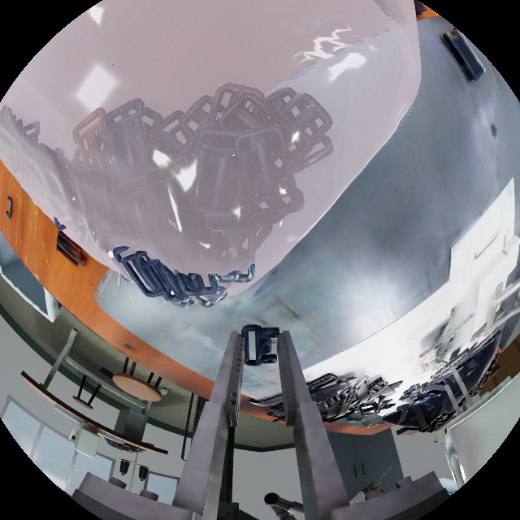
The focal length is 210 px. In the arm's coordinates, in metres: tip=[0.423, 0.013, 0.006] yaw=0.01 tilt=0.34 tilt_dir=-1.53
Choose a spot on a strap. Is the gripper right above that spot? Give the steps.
Strap: at (359, 387)
Spot straight below the gripper: (259, 293)
Gap right in the image ≈ 0.131 m
Gap up in the image ≈ -0.159 m
Image right, in the arm's axes = (cos(yaw), sin(yaw)) = (cos(0.01), sin(0.01)) = (1.000, 0.010)
Image up, in the arm's axes = (-sin(yaw), cos(yaw)) = (-0.010, 1.000)
Move = gap right × image right + gap up × image up = 0.131 × (1.000, 0.010) + (-0.159) × (-0.010, 1.000) = (0.133, -0.158) m
New position = tip + move = (0.423, 0.013) + (0.133, -0.158) = (0.556, -0.145) m
Distance to move = √(0.133² + (-0.158)²) = 0.207 m
Lined up (within 0.02 m)? 0.207 ≥ 0.02, so no
